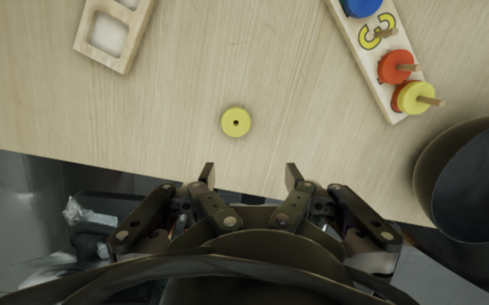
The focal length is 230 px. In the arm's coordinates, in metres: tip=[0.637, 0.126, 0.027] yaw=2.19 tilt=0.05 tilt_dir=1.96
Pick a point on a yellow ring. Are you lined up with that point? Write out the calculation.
Yellow ring: pixel (244, 120)
Where the gripper would land: (244, 138)
Gap right in the picture: about -0.002 m
Gap up in the picture: about 0.027 m
Picture right, in the arm's axes = (cos(yaw), sin(yaw)) = (cos(2.19), sin(2.19)) = (-0.580, 0.814)
Picture up, in the arm's axes = (-sin(yaw), cos(yaw)) = (-0.814, -0.580)
Move = gap right * picture right + gap up * picture up = -0.002 * (-0.580, 0.814) + 0.027 * (-0.814, -0.580) = (-0.021, -0.017) m
New position = tip + move = (0.637, 0.126) + (-0.021, -0.017) = (0.616, 0.109) m
Length of the move = sqrt((-0.021)^2 + (-0.017)^2) = 0.027 m
Lined up (within 0.02 m)? 0.027 >= 0.02, so no
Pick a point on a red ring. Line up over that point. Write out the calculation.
Red ring: pixel (394, 75)
Where the gripper would land: (244, 138)
Gap right in the picture: about 0.166 m
Gap up in the picture: about 0.080 m
Picture right, in the arm's axes = (cos(yaw), sin(yaw)) = (cos(2.19), sin(2.19)) = (-0.580, 0.814)
Picture up, in the arm's axes = (-sin(yaw), cos(yaw)) = (-0.814, -0.580)
Move = gap right * picture right + gap up * picture up = 0.166 * (-0.580, 0.814) + 0.080 * (-0.814, -0.580) = (-0.161, 0.089) m
New position = tip + move = (0.637, 0.126) + (-0.161, 0.089) = (0.476, 0.215) m
Length of the move = sqrt((-0.161)^2 + 0.089^2) = 0.184 m
Lined up already (within 0.02 m)? 0.184 >= 0.02, so no
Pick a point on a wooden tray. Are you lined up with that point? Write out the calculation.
Wooden tray: pixel (118, 45)
Where the gripper would land: (244, 138)
Gap right in the picture: about -0.138 m
Gap up in the picture: about 0.110 m
Picture right, in the arm's axes = (cos(yaw), sin(yaw)) = (cos(2.19), sin(2.19)) = (-0.580, 0.814)
Picture up, in the arm's axes = (-sin(yaw), cos(yaw)) = (-0.814, -0.580)
Move = gap right * picture right + gap up * picture up = -0.138 * (-0.580, 0.814) + 0.110 * (-0.814, -0.580) = (-0.009, -0.176) m
New position = tip + move = (0.637, 0.126) + (-0.009, -0.176) = (0.628, -0.050) m
Length of the move = sqrt((-0.009)^2 + (-0.176)^2) = 0.176 m
Lined up (within 0.02 m)? 0.176 >= 0.02, so no
